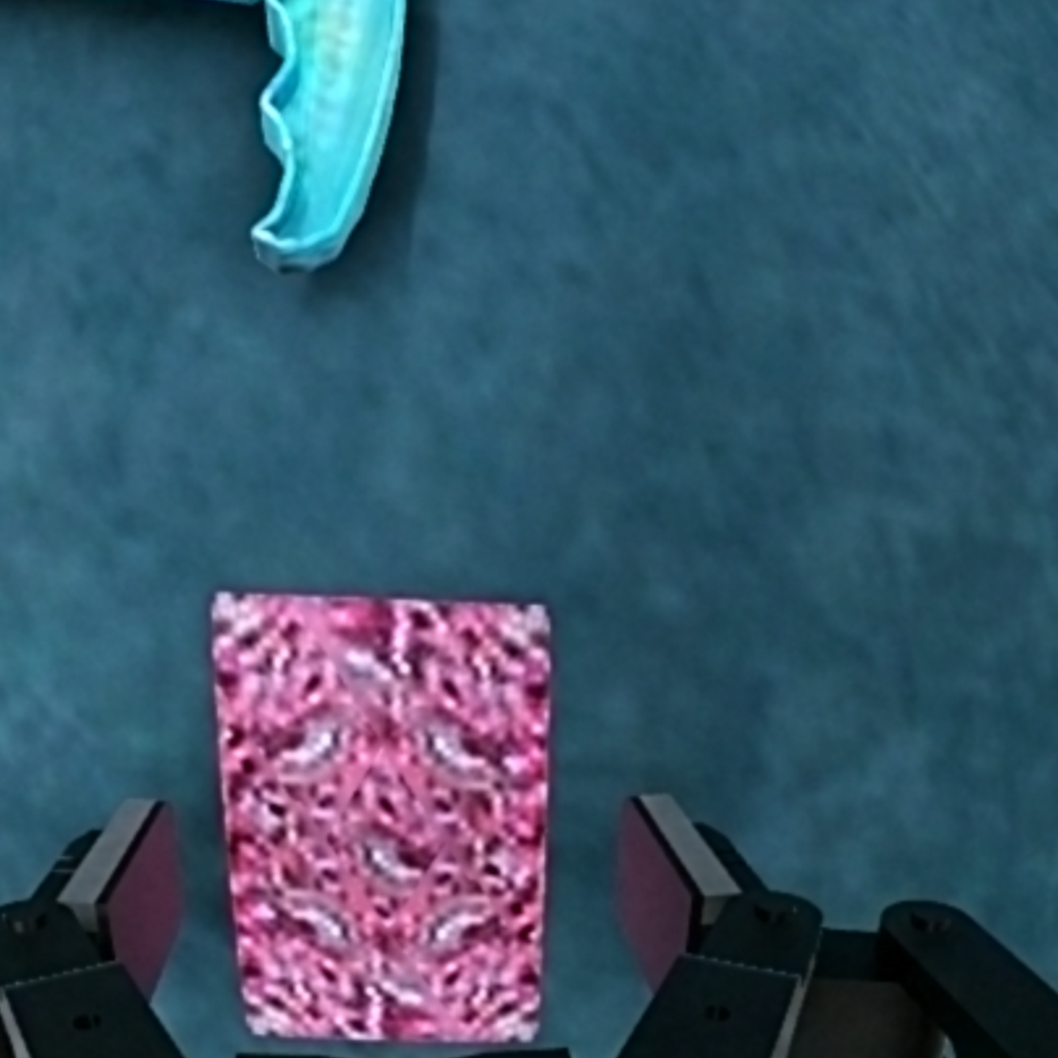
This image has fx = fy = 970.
Question: Not the length, the width: how wide is the pink patterned card at (315, 705)?
(A) 0.057 metres (B) 0.080 metres (C) 0.160 metres (D) 0.113 metres
Answer: A

Question: How far back from the lens is the pink patterned card at (315, 705)?
(A) 0.095 metres (B) 0.163 metres
Answer: B

